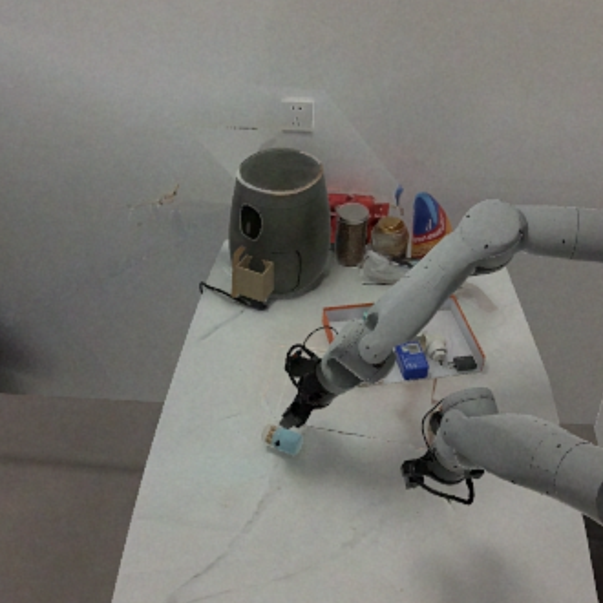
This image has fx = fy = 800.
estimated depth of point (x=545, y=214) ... 1.4 m
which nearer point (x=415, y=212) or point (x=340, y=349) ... Point (x=340, y=349)
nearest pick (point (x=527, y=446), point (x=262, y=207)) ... Point (x=527, y=446)
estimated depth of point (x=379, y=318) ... 1.3 m
